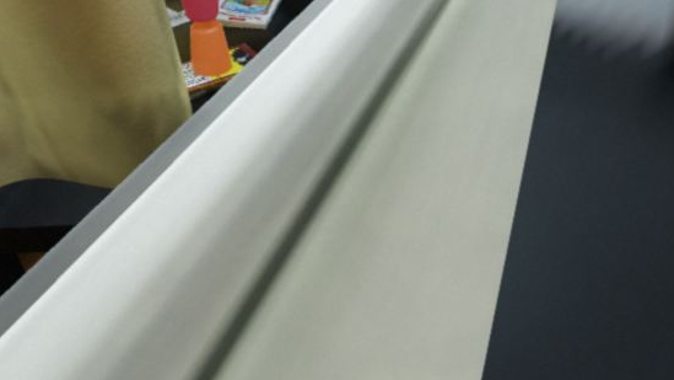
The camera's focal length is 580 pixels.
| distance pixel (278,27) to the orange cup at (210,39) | 30.5 centimetres |
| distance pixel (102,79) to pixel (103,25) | 3.8 centimetres |
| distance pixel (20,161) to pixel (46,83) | 8.4 centimetres |
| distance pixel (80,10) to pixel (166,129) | 10.3 centimetres |
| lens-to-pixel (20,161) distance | 42.6 centimetres |
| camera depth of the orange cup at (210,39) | 103.0 centimetres |
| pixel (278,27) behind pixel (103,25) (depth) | 96.6 centimetres |
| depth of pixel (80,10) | 33.0 centimetres |
